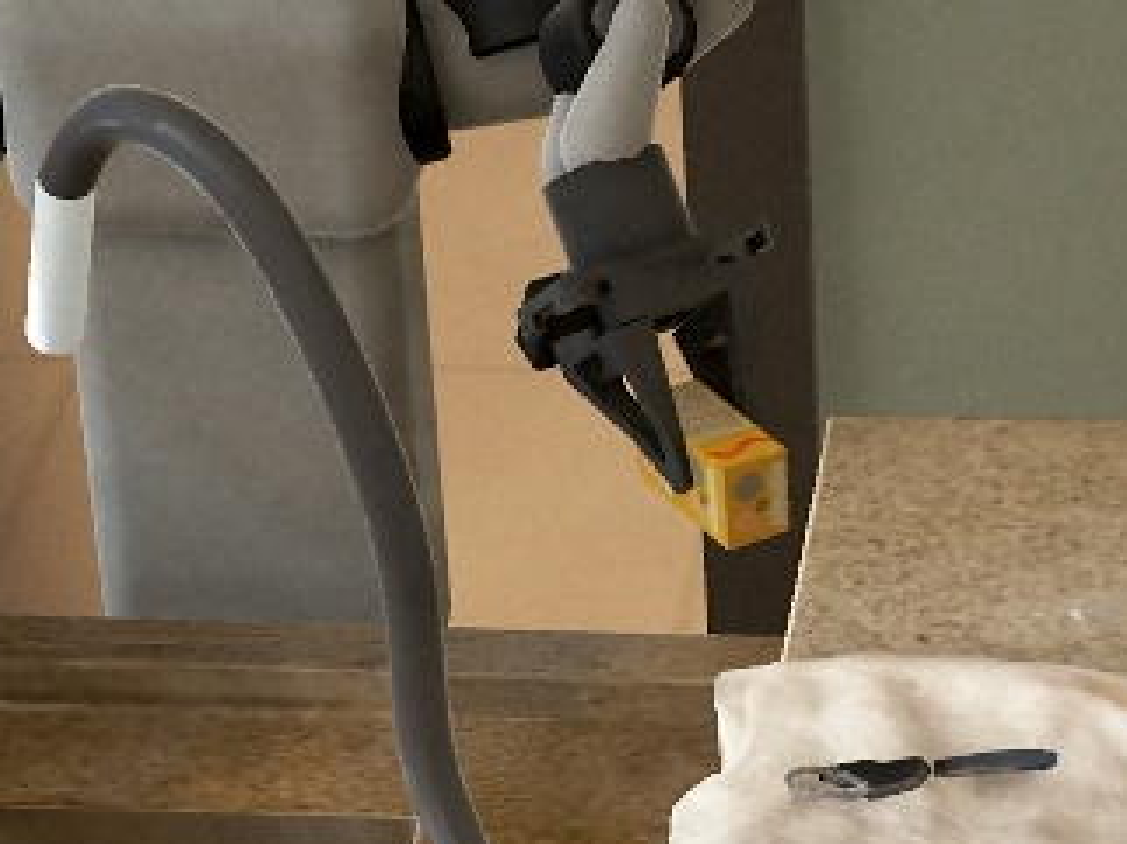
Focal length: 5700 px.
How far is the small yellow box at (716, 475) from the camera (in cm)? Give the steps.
Physical span: about 5.1 cm
Endpoints: (685, 514), (755, 426)
Apparent span = sqrt((755 - 685)^2 + (514 - 426)^2) = 112 px
Depth = focal length * physical span / apparent span = 5700 * 5.1 / 112 = 259.6 cm
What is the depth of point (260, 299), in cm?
279.6
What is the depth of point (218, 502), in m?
2.86
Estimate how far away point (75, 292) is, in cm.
222.5
